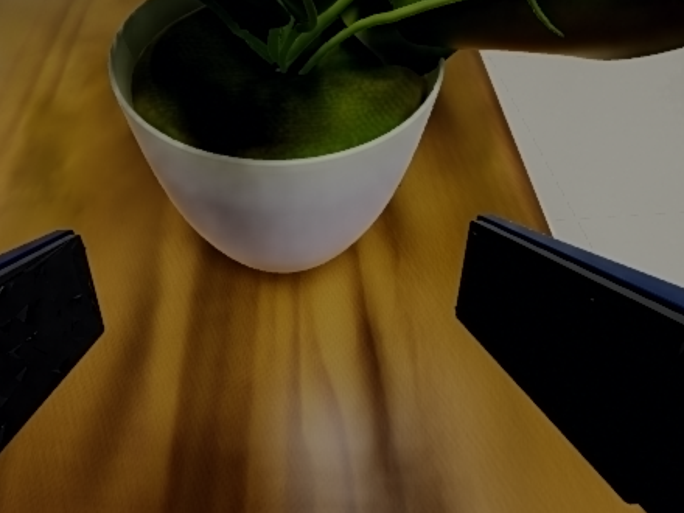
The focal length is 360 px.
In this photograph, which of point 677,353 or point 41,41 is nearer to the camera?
point 677,353

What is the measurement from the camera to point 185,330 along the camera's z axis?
145 mm

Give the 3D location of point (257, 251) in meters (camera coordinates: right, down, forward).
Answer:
(-0.029, -0.001, 0.117)

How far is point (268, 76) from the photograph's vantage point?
10.9 centimetres

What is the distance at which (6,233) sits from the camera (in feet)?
0.51

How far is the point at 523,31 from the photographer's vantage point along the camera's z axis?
0.09m

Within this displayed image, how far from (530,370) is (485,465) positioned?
90 millimetres

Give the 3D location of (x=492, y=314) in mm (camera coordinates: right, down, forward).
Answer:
(30, 13, 80)

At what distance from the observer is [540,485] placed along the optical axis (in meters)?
0.14

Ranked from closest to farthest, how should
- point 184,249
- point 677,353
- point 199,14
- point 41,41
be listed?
point 677,353, point 199,14, point 184,249, point 41,41

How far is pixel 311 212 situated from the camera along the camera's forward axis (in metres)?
0.10

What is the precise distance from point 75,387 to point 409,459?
0.13 meters

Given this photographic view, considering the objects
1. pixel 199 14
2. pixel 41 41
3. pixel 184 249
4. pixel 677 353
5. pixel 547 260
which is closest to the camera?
pixel 677 353

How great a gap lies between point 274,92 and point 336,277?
8.8 centimetres

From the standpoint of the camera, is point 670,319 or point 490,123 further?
point 490,123

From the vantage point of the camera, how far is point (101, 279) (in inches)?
5.96

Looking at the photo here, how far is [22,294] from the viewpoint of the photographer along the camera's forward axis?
0.180ft

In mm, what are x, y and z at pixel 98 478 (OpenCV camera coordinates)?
(-87, 79, 114)

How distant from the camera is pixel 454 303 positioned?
169mm

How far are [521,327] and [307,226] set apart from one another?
0.194 ft

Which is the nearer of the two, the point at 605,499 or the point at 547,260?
the point at 547,260

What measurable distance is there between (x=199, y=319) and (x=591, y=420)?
135 millimetres

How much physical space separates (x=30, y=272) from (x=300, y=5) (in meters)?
0.07
